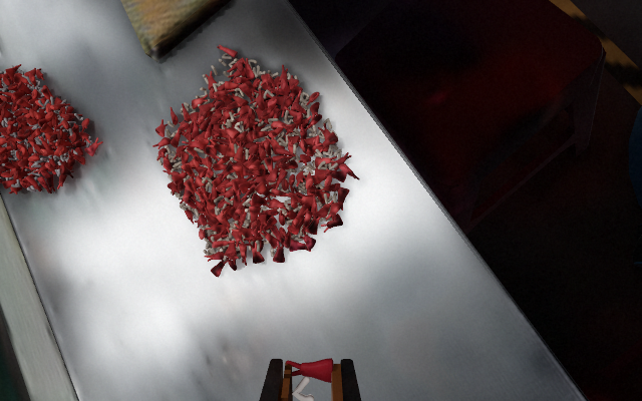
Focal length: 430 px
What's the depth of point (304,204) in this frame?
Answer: 289 mm
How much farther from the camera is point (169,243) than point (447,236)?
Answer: 55 mm
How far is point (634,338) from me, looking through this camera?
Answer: 885 mm
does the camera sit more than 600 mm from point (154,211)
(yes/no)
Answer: no
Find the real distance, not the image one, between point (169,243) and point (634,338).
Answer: 984 mm
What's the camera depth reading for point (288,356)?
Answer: 283 mm
